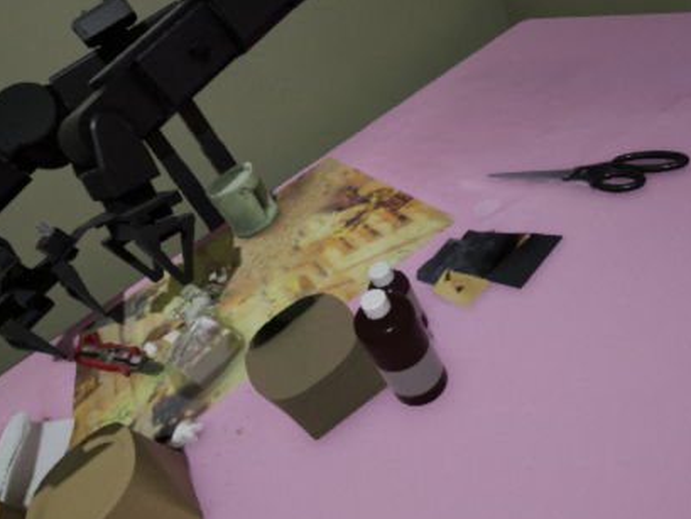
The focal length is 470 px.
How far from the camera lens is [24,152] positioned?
0.76 meters

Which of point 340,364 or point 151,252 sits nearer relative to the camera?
point 340,364

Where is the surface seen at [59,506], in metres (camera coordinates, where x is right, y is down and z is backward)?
(-0.212, 0.183, -0.347)

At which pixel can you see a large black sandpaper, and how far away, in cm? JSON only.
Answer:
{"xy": [485, 251], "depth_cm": 45.5}

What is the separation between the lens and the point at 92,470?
1.181ft

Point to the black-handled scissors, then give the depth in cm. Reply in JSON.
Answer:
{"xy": [587, 178], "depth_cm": 46.2}

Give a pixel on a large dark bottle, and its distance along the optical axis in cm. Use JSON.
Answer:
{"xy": [401, 352], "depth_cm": 33.0}

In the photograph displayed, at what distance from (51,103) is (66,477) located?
0.64 m

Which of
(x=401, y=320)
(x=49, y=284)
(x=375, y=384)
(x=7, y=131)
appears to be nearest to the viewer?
(x=401, y=320)

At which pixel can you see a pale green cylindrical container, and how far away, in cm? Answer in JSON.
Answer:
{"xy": [249, 213], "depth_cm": 65.9}

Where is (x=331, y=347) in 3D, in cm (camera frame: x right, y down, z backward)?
(-1.1, 6.6, -36.2)

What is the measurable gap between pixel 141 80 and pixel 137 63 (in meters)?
0.02

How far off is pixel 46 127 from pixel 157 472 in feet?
2.12

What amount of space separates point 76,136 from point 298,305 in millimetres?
275

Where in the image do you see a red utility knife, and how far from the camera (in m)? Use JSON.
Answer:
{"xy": [137, 364], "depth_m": 0.550}

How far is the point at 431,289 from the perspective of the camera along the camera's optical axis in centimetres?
44.5

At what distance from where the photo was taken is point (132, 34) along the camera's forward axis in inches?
30.40

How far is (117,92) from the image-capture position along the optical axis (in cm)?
46.7

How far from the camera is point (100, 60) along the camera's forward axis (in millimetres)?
765

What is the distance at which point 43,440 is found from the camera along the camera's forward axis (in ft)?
1.70

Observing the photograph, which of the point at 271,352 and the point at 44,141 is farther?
the point at 44,141

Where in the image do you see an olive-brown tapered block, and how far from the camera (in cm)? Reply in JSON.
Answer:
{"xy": [316, 355], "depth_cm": 36.2}

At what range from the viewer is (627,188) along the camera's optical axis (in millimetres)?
432
